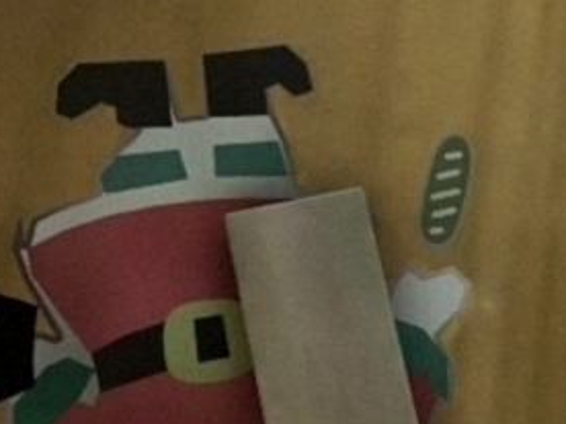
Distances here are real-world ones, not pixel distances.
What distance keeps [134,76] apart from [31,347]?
12.7 centimetres

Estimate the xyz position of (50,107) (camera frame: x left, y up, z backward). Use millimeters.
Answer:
(43, 19, -137)

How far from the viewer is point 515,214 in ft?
0.450

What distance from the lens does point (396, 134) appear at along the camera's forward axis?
13.9 cm

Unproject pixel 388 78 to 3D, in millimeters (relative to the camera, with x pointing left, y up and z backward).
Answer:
(-21, 26, -140)

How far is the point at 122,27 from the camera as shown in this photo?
5.50 inches

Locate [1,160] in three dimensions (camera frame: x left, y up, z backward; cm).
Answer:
(5.1, 0.9, -13.5)

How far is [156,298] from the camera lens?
0.433ft

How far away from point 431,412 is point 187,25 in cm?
8.5

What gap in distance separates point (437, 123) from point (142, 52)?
0.191ft

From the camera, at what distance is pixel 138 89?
0.138 metres

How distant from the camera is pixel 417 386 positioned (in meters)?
0.131

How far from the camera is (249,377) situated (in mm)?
130

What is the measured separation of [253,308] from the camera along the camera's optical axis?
0.386 ft

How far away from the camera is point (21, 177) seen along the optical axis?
134 millimetres
